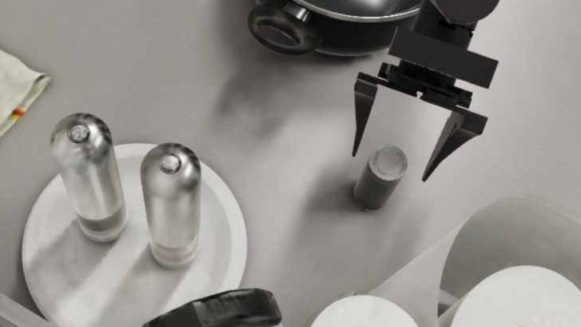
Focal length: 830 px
spatial distance the silver mill at column 96, row 229 to the black cylindrical container at column 376, row 199:
0.294 meters
the silver mill at column 96, row 229 z distance from camera:
0.837 meters
distance camera to the surface at column 105, row 131:
0.695 meters
